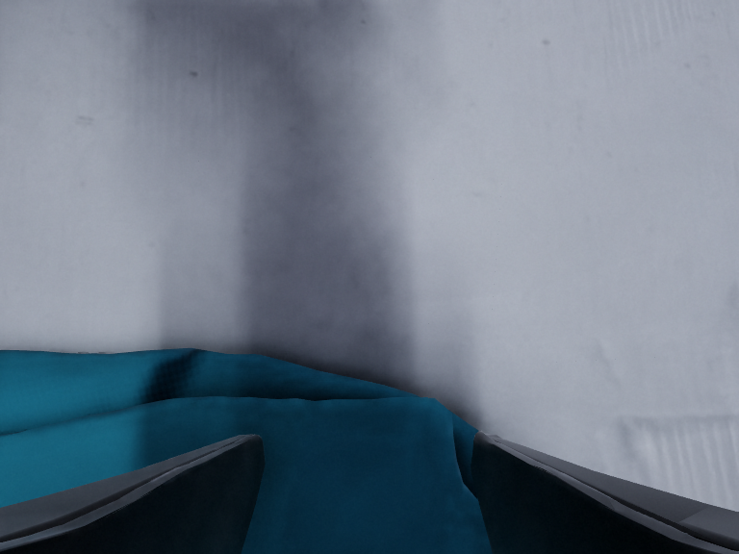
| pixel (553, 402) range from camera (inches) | 5.5 |
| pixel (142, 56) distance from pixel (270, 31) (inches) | 2.0 |
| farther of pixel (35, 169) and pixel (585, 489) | pixel (35, 169) |
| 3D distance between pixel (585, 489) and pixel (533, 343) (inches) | 3.7 |
